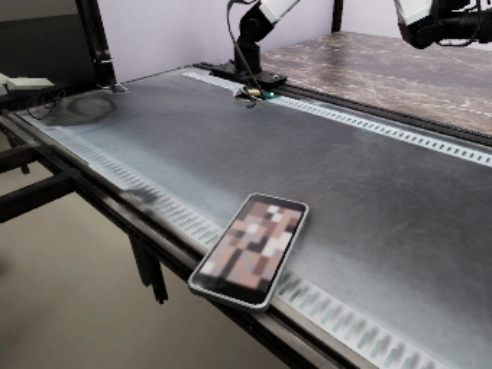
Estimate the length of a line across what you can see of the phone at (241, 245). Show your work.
True size ≈ 7.7 cm
Edge pixels: (218, 235), (286, 265)
Size in the image = sqrt((286 - 218)^2 + (265 - 235)^2) = 74 px
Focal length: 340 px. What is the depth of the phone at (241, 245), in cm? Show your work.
Depth = focal length * true size / size in the image = 340 * 7.7 / 74 = 35.4 cm
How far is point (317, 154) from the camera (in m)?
0.522
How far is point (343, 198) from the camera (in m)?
0.426
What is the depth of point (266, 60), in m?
1.013
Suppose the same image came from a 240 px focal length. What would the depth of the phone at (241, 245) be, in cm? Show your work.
Depth = focal length * true size / size in the image = 240 * 7.7 / 74 = 25.0 cm
